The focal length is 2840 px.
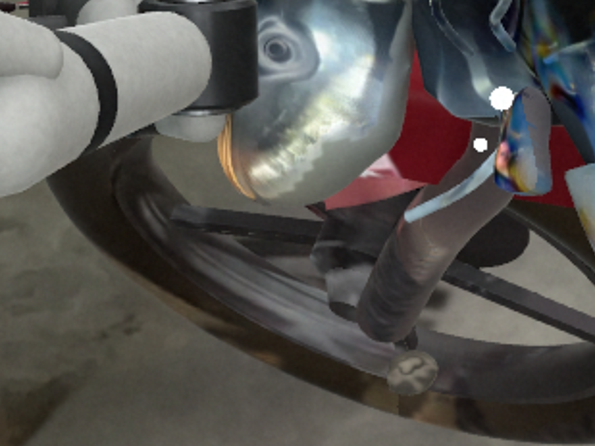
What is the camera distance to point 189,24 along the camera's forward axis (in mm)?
1473

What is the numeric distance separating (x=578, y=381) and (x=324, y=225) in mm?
265

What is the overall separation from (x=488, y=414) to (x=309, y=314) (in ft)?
0.606

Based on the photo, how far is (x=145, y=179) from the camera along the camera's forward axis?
7.974 feet

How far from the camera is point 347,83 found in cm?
174.5

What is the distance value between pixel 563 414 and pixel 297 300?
266mm

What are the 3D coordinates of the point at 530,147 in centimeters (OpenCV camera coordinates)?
(14.0, -4.6, 171.0)

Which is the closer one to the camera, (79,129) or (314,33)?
(79,129)

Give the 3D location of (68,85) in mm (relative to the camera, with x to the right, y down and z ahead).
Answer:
(-107, -64, 1326)

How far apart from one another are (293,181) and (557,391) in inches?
29.25

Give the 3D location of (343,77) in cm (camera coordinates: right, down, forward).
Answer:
(2.8, -8.9, 174.3)

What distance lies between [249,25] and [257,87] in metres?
0.035

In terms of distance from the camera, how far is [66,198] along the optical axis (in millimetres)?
2447

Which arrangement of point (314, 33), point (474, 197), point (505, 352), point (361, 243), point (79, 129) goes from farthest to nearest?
point (505, 352), point (361, 243), point (474, 197), point (314, 33), point (79, 129)

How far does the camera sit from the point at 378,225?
233.9 cm

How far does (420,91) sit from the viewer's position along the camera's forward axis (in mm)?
1970

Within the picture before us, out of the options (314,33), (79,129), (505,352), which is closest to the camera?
(79,129)

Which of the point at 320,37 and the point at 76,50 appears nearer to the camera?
the point at 76,50

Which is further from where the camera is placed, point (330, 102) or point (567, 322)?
point (567, 322)

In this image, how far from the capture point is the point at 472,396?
8.342ft

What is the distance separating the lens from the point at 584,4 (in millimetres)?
1724

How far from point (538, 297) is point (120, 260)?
389 millimetres

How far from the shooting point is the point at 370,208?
2.347 m
